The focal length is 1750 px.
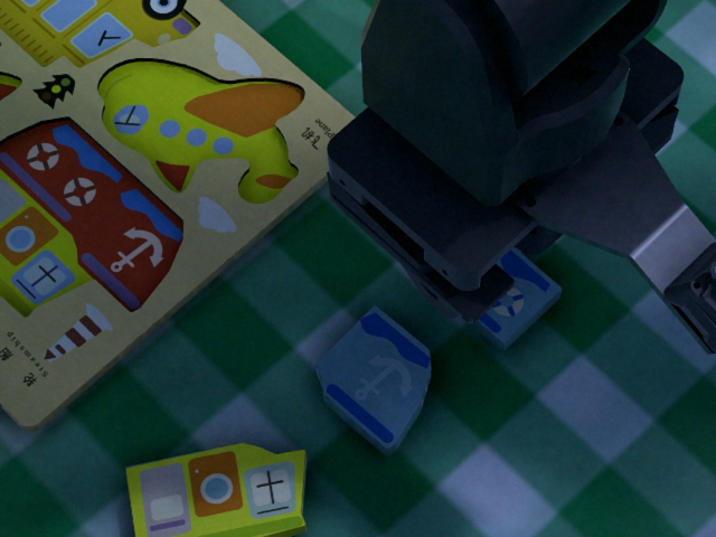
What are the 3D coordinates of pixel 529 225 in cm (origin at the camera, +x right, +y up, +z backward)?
(5.2, 1.3, -53.5)

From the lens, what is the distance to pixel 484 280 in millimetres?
558

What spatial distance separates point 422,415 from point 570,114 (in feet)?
0.586

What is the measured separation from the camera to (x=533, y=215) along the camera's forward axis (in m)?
0.532

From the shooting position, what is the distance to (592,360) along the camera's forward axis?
2.126 feet

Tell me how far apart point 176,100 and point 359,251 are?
99 mm

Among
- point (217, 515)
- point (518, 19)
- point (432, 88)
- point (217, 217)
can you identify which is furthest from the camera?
point (217, 217)

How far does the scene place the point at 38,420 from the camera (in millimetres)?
636

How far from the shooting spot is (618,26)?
1.660 ft

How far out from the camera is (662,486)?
0.626 metres

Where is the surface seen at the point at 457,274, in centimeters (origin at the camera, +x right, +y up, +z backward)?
(3.0, -0.2, -53.1)

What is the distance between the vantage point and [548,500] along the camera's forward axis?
0.624m

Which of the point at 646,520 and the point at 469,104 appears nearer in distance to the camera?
the point at 469,104

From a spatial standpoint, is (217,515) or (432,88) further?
(217,515)

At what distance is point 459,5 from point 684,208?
0.391ft

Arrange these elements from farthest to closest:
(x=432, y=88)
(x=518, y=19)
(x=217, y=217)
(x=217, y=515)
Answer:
(x=217, y=217) → (x=217, y=515) → (x=432, y=88) → (x=518, y=19)

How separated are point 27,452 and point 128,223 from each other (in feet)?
0.320

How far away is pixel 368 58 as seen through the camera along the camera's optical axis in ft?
1.660

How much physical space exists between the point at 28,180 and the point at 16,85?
0.146 feet

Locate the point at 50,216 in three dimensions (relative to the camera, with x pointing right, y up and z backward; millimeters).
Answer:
(-119, 20, -676)

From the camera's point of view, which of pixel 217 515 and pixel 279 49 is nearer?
pixel 217 515

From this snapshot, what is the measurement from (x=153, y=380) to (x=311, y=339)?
60 millimetres

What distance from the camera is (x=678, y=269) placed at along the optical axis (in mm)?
528
